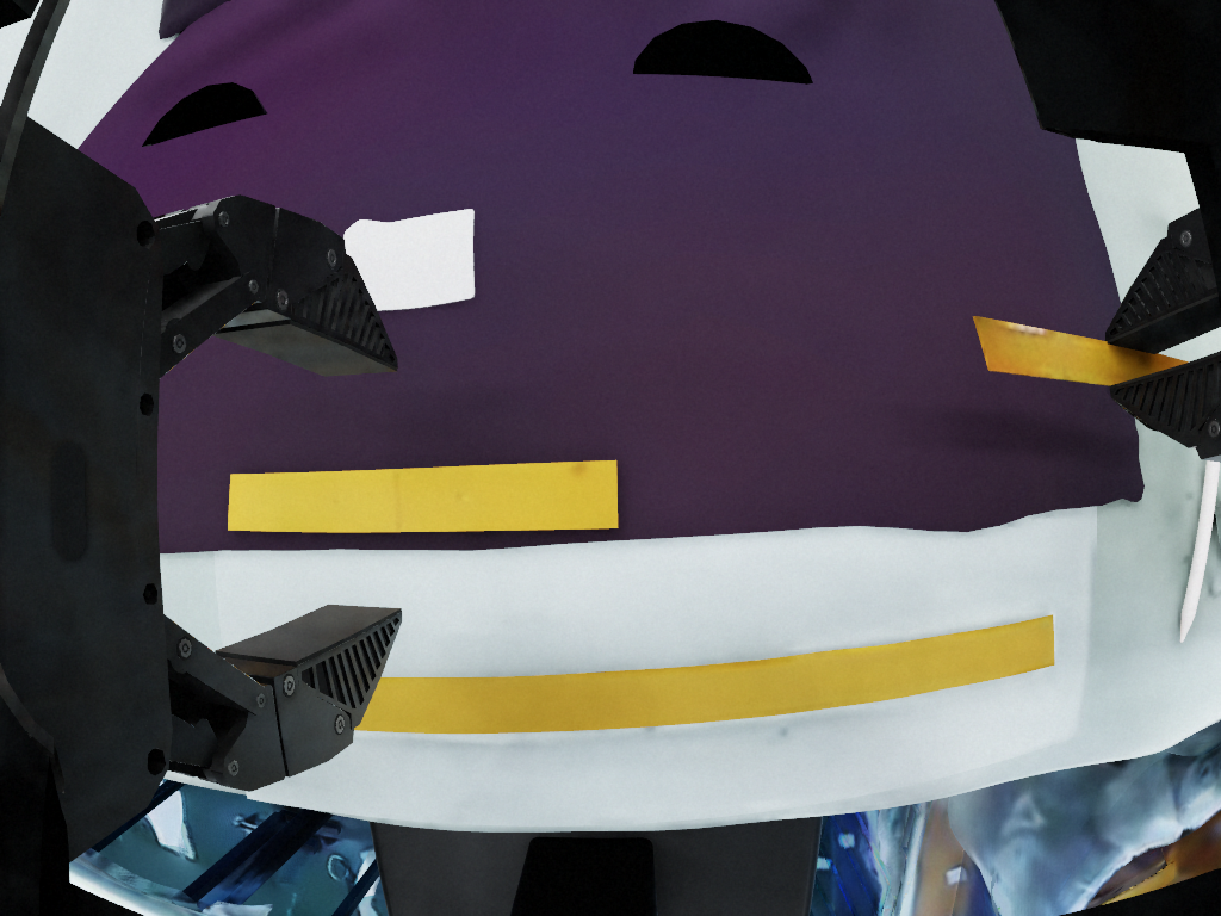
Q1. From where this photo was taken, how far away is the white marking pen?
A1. Around 8.5 in

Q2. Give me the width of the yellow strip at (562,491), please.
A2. Around 1.0 in

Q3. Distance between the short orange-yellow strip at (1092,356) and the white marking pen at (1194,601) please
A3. Around 7.2 in

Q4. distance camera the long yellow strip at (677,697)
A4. Around 9.0 in

